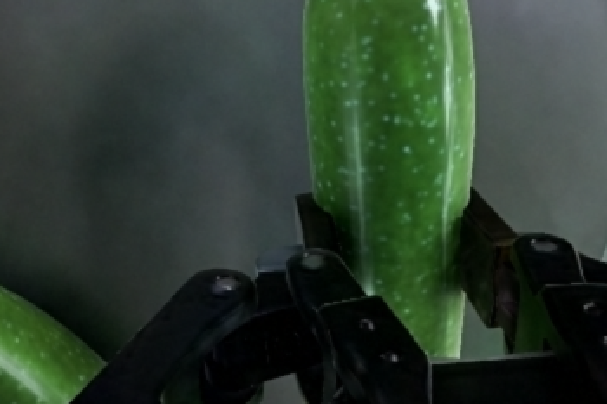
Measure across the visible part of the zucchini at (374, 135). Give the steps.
Actual span ~ 3.9 cm
Opposite edges: (309, 135), (475, 135)
Span in the image = 475 - 309 = 166 px
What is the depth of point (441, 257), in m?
0.147
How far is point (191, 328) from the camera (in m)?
0.105
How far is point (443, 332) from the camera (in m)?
0.155
